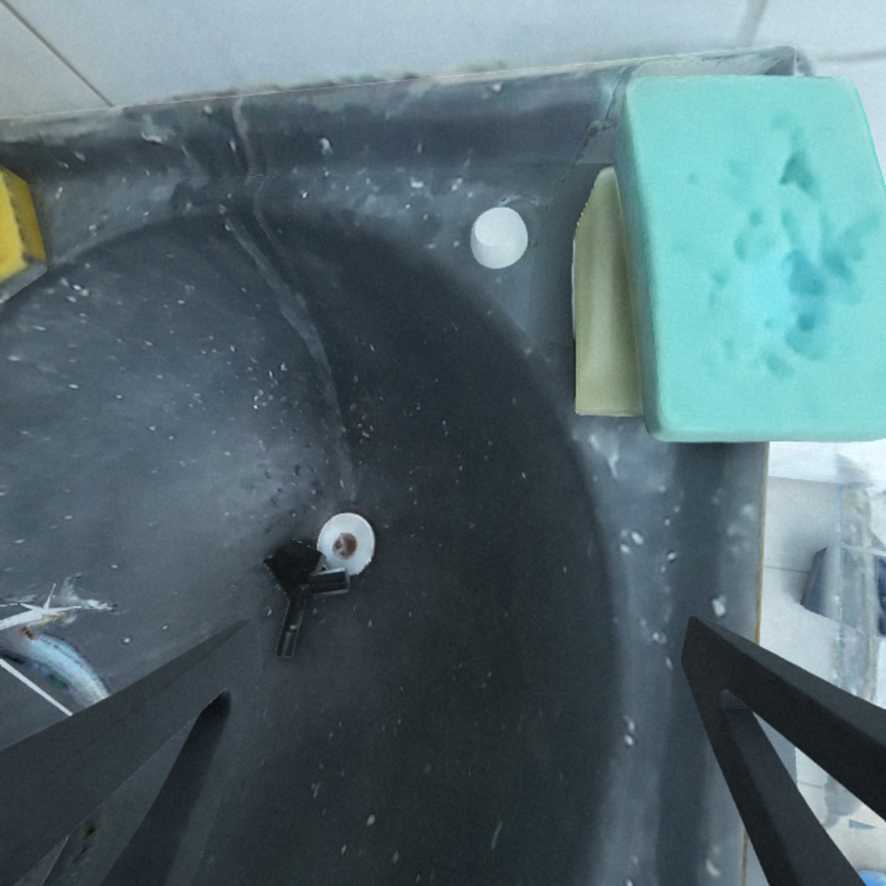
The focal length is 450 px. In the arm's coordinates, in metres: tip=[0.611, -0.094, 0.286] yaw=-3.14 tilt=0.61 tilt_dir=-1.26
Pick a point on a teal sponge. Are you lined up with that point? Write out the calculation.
Teal sponge: at (782, 319)
Spot straight below the gripper: (528, 574)
Gap right in the picture: about 0.088 m
Gap up in the picture: about 0.083 m
Picture right, in the arm's axes = (cos(yaw), sin(yaw)) = (cos(-3.14), sin(-3.14)) = (-1.000, -0.002)
Picture up, in the arm's axes = (-sin(yaw), cos(yaw)) = (0.002, -1.000)
Move = gap right * picture right + gap up * picture up = 0.088 * (-1.000, -0.002) + 0.083 * (0.002, -1.000) = (-0.088, -0.083) m
New position = tip + move = (0.611, -0.094) + (-0.088, -0.083) = (0.523, -0.177) m
Distance to move = sqrt((-0.088)^2 + (-0.083)^2) = 0.121 m
Lined up (within 0.02 m)? 0.121 >= 0.02, so no
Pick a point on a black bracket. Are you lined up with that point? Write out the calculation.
Black bracket: at (310, 583)
Spot straight below the gripper: (528, 574)
Gap right in the picture: about -0.196 m
Gap up in the picture: about -0.014 m
Picture right, in the arm's axes = (cos(yaw), sin(yaw)) = (cos(-3.14), sin(-3.14)) = (-1.000, -0.002)
Picture up, in the arm's axes = (-sin(yaw), cos(yaw)) = (0.002, -1.000)
Move = gap right * picture right + gap up * picture up = -0.196 * (-1.000, -0.002) + (-0.014) * (0.002, -1.000) = (0.196, 0.014) m
New position = tip + move = (0.611, -0.094) + (0.196, 0.014) = (0.807, -0.080) m
Distance to move = sqrt(0.196^2 + 0.014^2) = 0.196 m
Lined up (within 0.02 m)? 0.196 >= 0.02, so no
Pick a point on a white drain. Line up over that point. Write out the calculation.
White drain: at (341, 541)
Spot straight below the gripper: (528, 574)
Gap right in the picture: about -0.186 m
Gap up in the picture: about 0.021 m
Picture right, in the arm's axes = (cos(yaw), sin(yaw)) = (cos(-3.14), sin(-3.14)) = (-1.000, -0.002)
Picture up, in the arm's axes = (-sin(yaw), cos(yaw)) = (0.002, -1.000)
Move = gap right * picture right + gap up * picture up = -0.186 * (-1.000, -0.002) + 0.021 * (0.002, -1.000) = (0.186, -0.021) m
New position = tip + move = (0.611, -0.094) + (0.186, -0.021) = (0.797, -0.115) m
Distance to move = sqrt(0.186^2 + (-0.021)^2) = 0.187 m
Lined up before moving (within 0.02 m)? 0.187 >= 0.02, so no
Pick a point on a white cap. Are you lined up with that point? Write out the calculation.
White cap: at (487, 240)
Spot straight below the gripper: (528, 574)
Gap right in the picture: about -0.001 m
Gap up in the picture: about 0.151 m
Picture right, in the arm's axes = (cos(yaw), sin(yaw)) = (cos(-3.14), sin(-3.14)) = (-1.000, -0.002)
Picture up, in the arm's axes = (-sin(yaw), cos(yaw)) = (0.002, -1.000)
Move = gap right * picture right + gap up * picture up = -0.001 * (-1.000, -0.002) + 0.151 * (0.002, -1.000) = (0.001, -0.151) m
New position = tip + move = (0.611, -0.094) + (0.001, -0.151) = (0.612, -0.245) m
Distance to move = sqrt(0.001^2 + (-0.151)^2) = 0.151 m
Lined up (within 0.02 m)? 0.151 >= 0.02, so no
